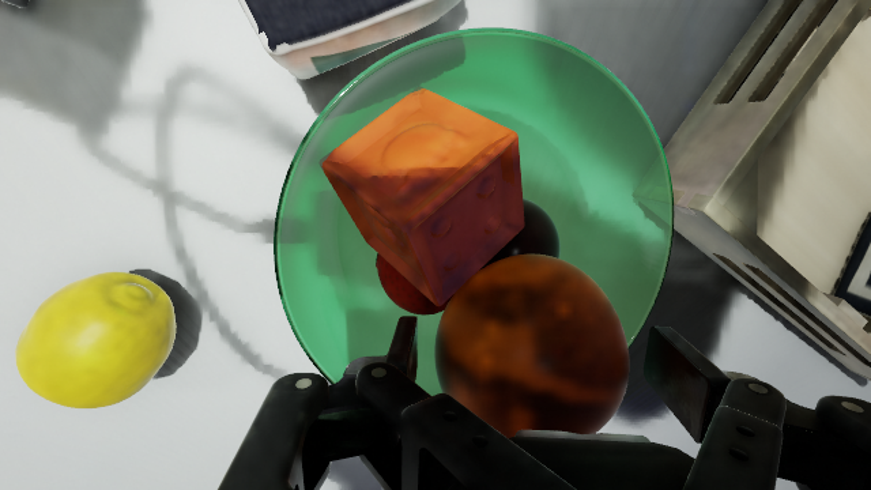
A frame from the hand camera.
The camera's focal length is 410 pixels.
Distance and direction, both horizontal and vertical, from the gripper's aim to point (x=777, y=135)?
[1] right 17.4 centimeters / down 7.7 centimeters
[2] right 17.4 centimeters / up 7.7 centimeters
[3] left 17.4 centimeters / down 7.7 centimeters
[4] left 17.4 centimeters / up 7.7 centimeters
=> 2
Point (x=124, y=2) — left of the gripper or not?
[1] Yes
[2] No
=> 1
Would you say point (x=208, y=91) is left or right of the gripper?
[1] left
[2] right
=> 1
Question for the scene: gripper goes 4.8 centimeters ahead in its facing direction — is point (x=124, y=2) still beyond it?
[1] No
[2] Yes
=> 1
How much up-down offset separates point (x=124, y=2) from the TCP's approach line in the tool frame?
[1] up 13.1 centimeters
[2] down 13.1 centimeters
=> 1
